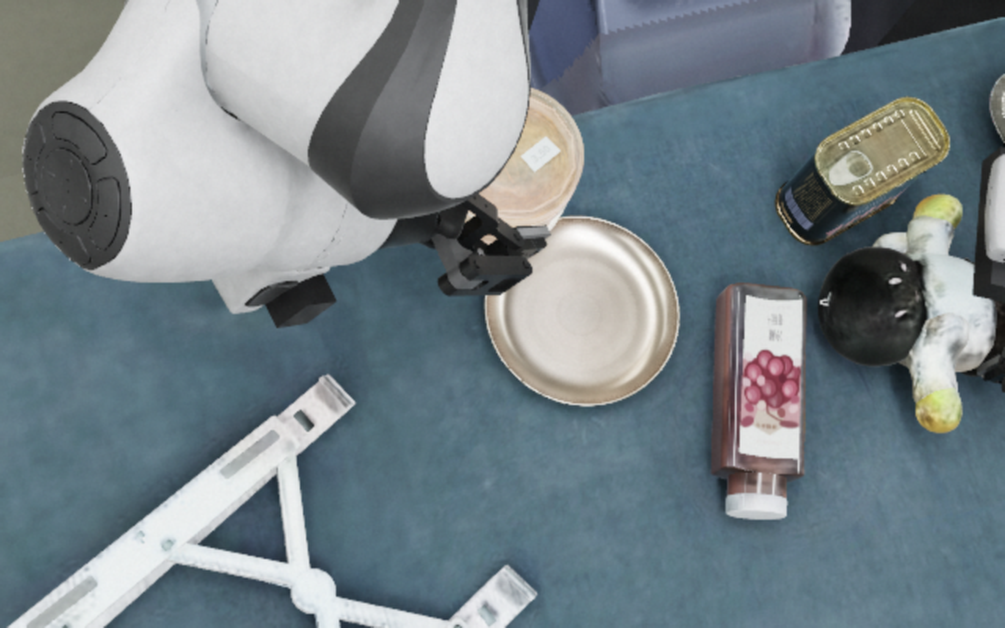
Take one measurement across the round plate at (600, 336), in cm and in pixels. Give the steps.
Real size ≈ 13.7 cm
Edges: (525, 384), (652, 249)
Size in the image = √((652 - 525)² + (384 - 249)²) = 185 px
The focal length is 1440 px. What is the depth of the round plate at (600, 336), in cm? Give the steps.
Depth = focal length × real size / size in the image = 1440 × 13.7 / 185 = 106.6 cm
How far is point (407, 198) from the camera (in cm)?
56.7
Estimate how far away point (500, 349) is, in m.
1.00
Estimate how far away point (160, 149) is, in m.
0.58
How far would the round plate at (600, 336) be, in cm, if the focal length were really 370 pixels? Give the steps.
Depth = focal length × real size / size in the image = 370 × 13.7 / 185 = 27.4 cm
